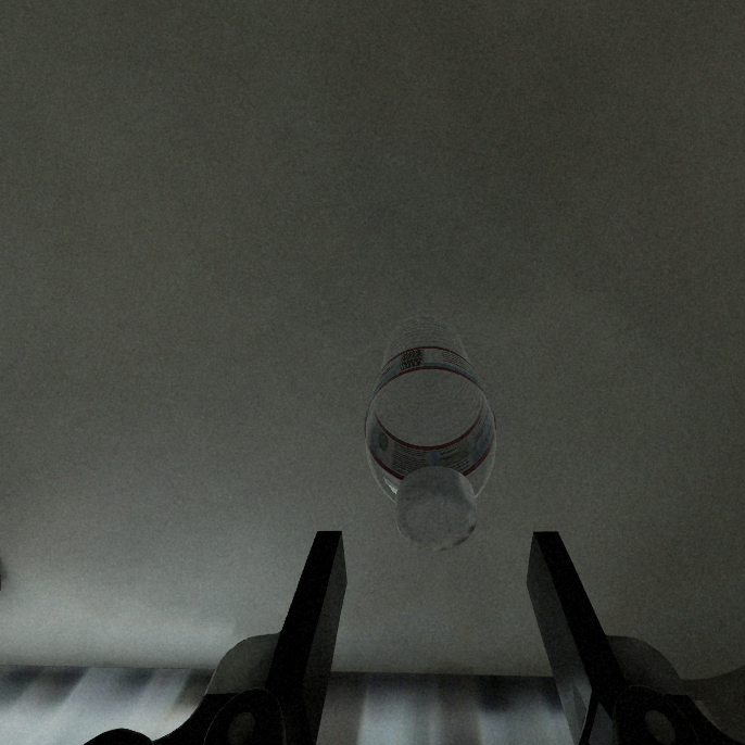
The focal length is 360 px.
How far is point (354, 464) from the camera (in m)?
0.341
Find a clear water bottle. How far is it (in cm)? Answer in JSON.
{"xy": [439, 388], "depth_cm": 15.1}
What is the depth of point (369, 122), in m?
0.249
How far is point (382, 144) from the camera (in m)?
0.253
